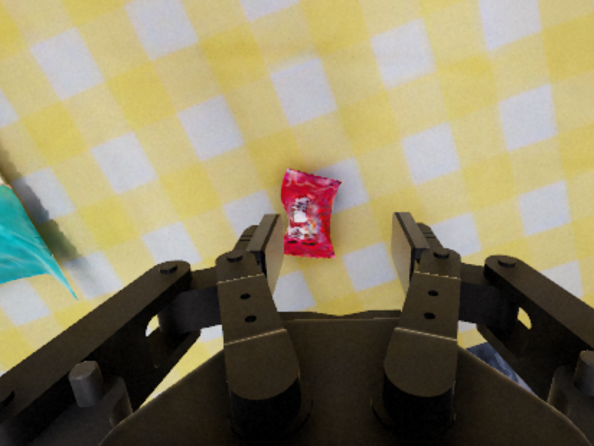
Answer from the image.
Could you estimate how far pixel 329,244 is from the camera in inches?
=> 8.2 inches
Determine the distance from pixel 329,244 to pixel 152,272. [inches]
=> 4.4 inches
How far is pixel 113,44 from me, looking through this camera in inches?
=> 7.6 inches
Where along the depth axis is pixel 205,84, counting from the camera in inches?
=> 7.6 inches
